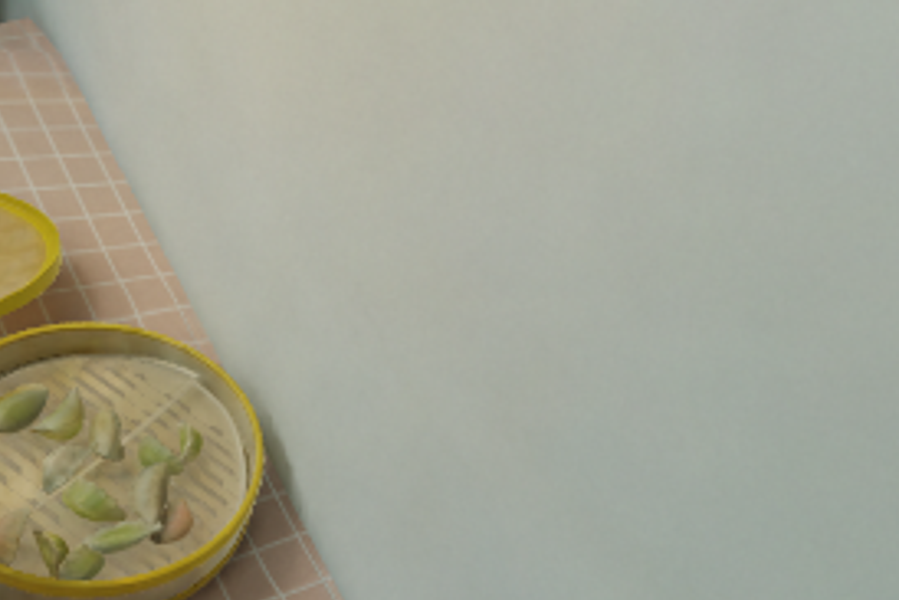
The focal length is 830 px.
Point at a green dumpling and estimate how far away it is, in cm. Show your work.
Pixel: (106, 509)
Opposite edges: (65, 485), (118, 520)
Apparent size = sqrt((118 - 65)^2 + (520 - 485)^2) = 64 px
Physical size: about 4.9 cm
Depth = focal length * physical size / apparent size = 830 * 4.9 / 64 = 63.5 cm
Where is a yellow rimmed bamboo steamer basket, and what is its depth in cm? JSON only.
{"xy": [172, 581], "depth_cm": 64.8}
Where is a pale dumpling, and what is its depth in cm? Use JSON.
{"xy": [155, 480], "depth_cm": 68.6}
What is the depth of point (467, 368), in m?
0.512
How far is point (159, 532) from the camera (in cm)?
67.4
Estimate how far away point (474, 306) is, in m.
0.492
